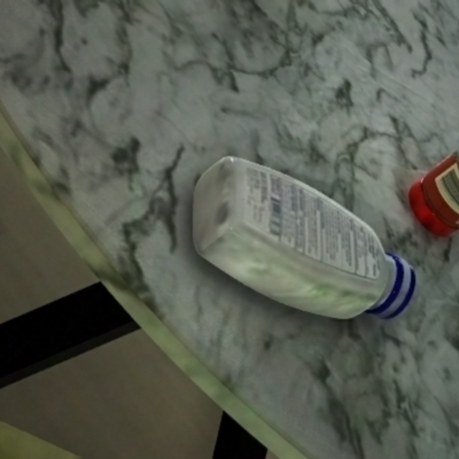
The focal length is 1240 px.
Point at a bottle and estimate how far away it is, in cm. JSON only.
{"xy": [267, 247], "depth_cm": 66.3}
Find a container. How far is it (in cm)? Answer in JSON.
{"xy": [456, 202], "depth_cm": 81.9}
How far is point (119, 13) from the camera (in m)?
0.745
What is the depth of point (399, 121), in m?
0.891
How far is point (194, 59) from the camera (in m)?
0.770
